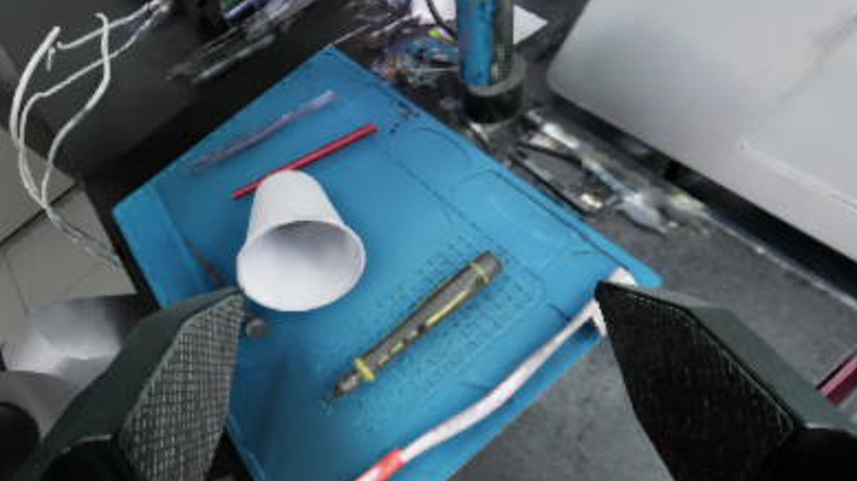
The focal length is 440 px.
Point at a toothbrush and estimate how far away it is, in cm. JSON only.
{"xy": [490, 398], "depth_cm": 21.2}
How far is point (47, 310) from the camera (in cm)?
37.6
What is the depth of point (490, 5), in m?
0.23
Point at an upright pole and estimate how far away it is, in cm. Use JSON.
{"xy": [501, 100], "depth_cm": 28.2}
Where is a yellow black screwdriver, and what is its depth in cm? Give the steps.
Pixel: (446, 298)
Edges: (323, 403), (497, 256)
Apparent span = √((497 − 323)² + (403 − 256)²) = 228 px
True span ≈ 12.3 cm
Depth = focal length × true span ÷ apparent span = 440 × 12.3 ÷ 228 = 23.7 cm
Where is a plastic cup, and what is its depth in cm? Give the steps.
Pixel: (300, 254)
Edges: (287, 310), (321, 188)
Apparent span = √((321 − 287)² + (310 − 188)²) = 127 px
True span ≈ 7.6 cm
Depth = focal length × true span ÷ apparent span = 440 × 7.6 ÷ 127 = 26.3 cm
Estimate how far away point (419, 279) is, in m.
0.26
